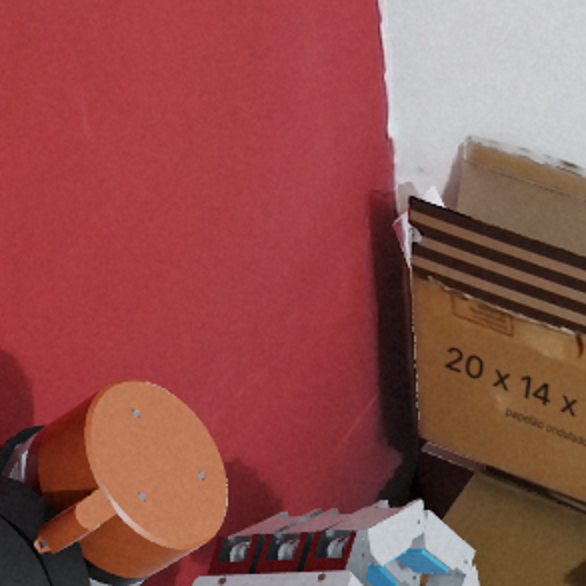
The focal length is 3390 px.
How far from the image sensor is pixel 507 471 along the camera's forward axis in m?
2.221

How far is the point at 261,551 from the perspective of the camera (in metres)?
1.839

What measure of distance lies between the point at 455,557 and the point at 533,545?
0.996ft

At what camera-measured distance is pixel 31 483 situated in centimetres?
160.0

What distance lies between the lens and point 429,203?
2.115 meters

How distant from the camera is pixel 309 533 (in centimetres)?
183.4

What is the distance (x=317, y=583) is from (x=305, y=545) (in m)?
0.031

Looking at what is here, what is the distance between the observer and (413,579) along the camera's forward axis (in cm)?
191.5

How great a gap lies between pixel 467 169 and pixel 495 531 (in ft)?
0.776

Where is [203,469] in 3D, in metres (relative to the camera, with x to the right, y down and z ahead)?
(-0.043, 0.084, 1.621)

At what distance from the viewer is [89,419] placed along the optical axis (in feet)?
5.195

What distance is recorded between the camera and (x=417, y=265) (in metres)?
2.160

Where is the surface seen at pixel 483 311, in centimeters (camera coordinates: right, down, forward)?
(12.1, 1.1, 215.1)

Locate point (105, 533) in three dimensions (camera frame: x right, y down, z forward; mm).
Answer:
(-87, 112, 1579)

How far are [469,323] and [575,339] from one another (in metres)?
0.079

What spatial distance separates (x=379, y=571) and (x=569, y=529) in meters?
0.333

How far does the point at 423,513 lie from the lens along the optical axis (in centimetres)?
186.4
